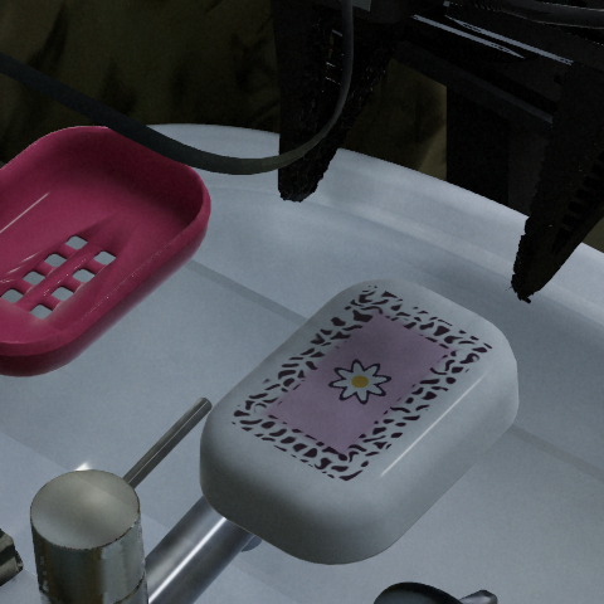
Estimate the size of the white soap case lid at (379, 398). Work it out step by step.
Physical span: about 11.6 cm
Edge pixels: (248, 530), (469, 309)
Span in the image = sqrt((469 - 248)^2 + (530 - 309)^2) = 313 px
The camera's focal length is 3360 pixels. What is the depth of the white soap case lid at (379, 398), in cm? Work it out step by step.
Distance from the camera = focal length * physical span / span in the image = 3360 * 11.6 / 313 = 124.5 cm
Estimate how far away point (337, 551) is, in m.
1.15
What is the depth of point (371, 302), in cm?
120.3
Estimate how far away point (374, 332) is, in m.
1.19
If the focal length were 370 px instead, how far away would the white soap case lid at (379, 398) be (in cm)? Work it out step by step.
Distance from the camera = focal length * physical span / span in the image = 370 * 11.6 / 313 = 13.7 cm
